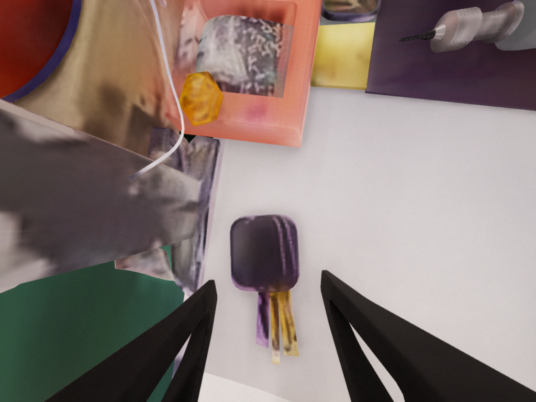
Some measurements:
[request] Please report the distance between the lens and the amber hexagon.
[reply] 4.1 in
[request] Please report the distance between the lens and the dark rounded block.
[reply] 4.6 in
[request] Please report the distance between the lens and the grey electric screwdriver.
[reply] 4.1 in
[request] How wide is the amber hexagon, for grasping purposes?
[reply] 1.0 in
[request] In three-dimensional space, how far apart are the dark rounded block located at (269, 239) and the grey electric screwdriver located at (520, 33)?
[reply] 7.1 in
